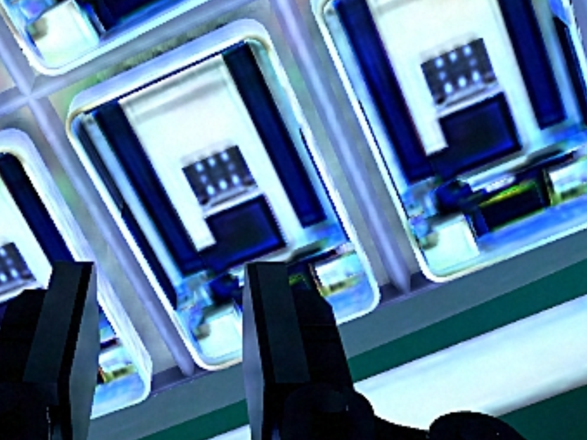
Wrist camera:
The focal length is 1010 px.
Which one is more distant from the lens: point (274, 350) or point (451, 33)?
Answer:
Point (451, 33), by depth.
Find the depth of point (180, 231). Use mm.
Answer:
I'd say 342 mm.
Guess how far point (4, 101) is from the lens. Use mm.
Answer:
It's roughly 313 mm from the lens.
